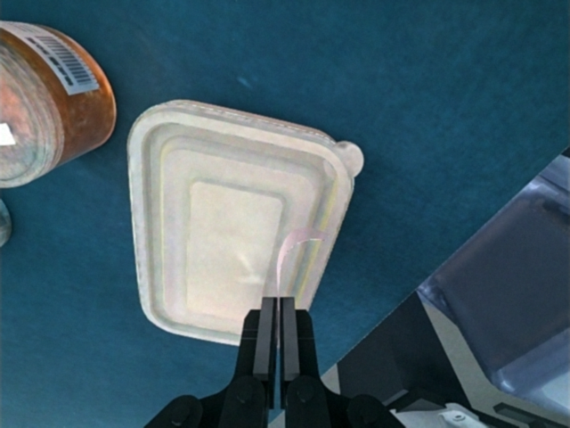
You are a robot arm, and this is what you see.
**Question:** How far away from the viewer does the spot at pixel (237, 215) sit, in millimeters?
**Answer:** Close to 164 millimeters.

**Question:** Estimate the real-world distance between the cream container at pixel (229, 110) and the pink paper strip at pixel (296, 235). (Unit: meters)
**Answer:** Just about 0.082 meters.

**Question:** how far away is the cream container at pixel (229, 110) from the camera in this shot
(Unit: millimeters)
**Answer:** The camera is 148 millimeters from the cream container at pixel (229, 110).

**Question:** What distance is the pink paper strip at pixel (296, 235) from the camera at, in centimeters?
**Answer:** It's roughly 10.9 centimeters from the lens.

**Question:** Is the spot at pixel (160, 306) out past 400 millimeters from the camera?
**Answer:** No

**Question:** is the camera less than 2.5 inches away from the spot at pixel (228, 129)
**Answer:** No

